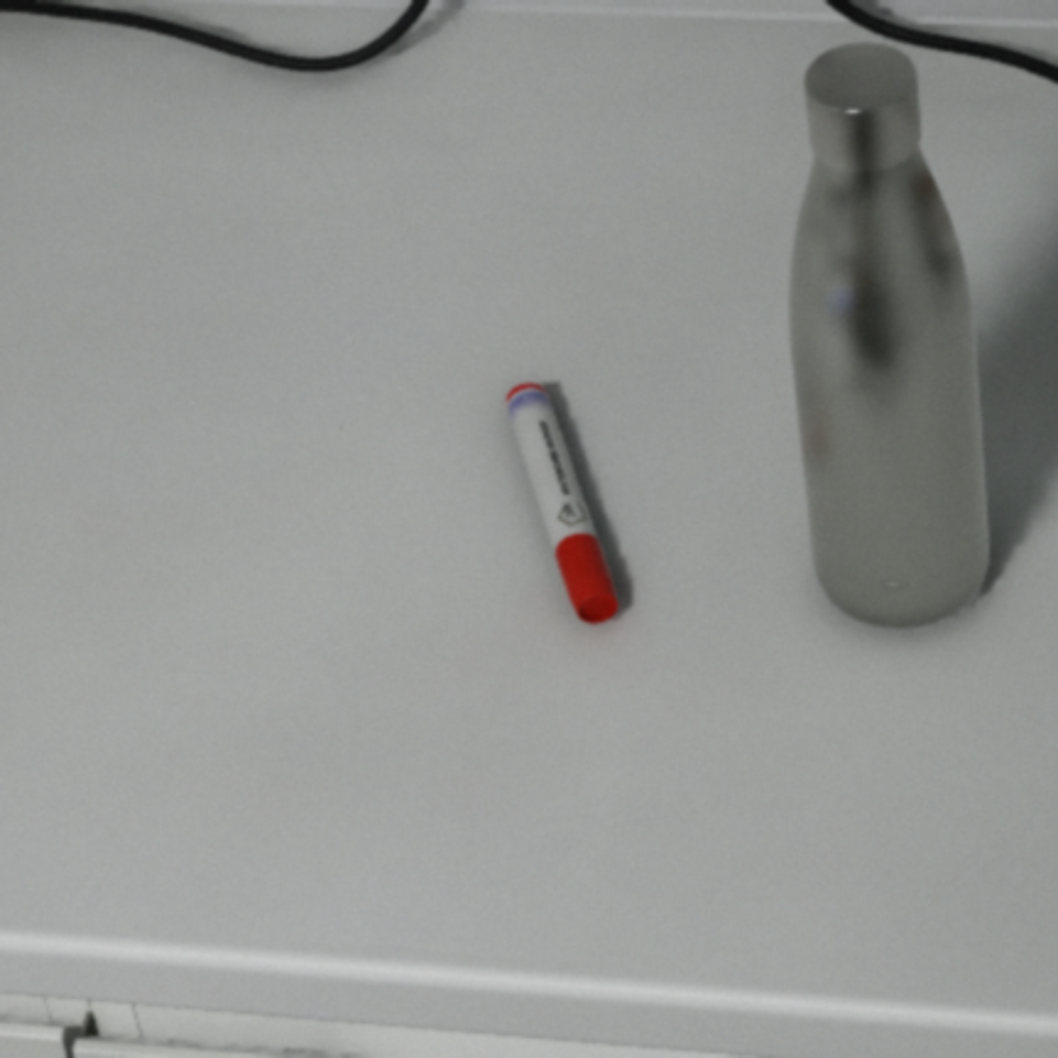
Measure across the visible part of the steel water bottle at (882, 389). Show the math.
Actual size ≈ 6.9 cm
Endpoints: (796, 396), (979, 383)
Size in pixels = sqrt((979 - 796)^2 + (396 - 383)^2) = 183 px
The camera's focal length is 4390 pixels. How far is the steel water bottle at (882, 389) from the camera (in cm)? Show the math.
Depth = focal length * actual size / size in pixels = 4390 * 6.9 / 183 = 165.5 cm
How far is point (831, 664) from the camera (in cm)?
170.4
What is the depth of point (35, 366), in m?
1.892
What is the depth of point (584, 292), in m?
1.884
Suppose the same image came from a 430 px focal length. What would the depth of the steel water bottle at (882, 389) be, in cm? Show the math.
Depth = focal length * actual size / size in pixels = 430 * 6.9 / 183 = 16.2 cm
